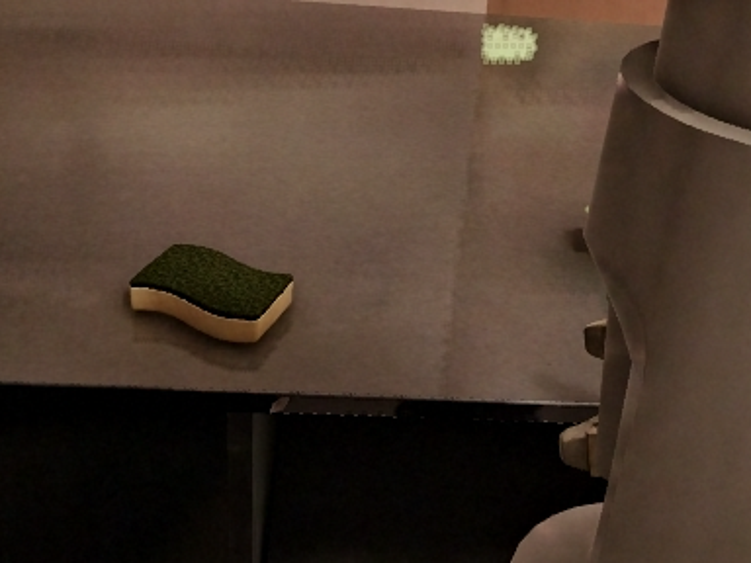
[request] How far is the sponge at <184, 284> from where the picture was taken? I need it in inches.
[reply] 33.2 in
